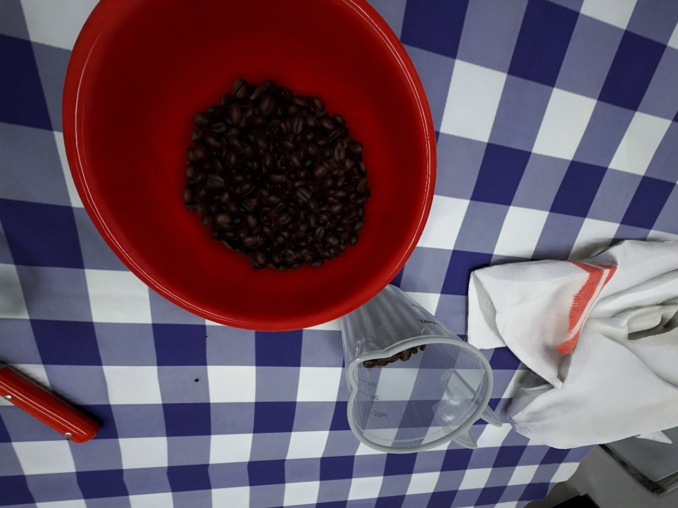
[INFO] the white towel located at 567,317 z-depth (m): 0.187
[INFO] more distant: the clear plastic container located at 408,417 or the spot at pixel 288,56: clear plastic container located at 408,417
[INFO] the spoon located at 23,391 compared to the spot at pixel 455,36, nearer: spot at pixel 455,36
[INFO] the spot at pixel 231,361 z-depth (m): 0.189
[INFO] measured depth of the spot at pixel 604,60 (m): 0.155
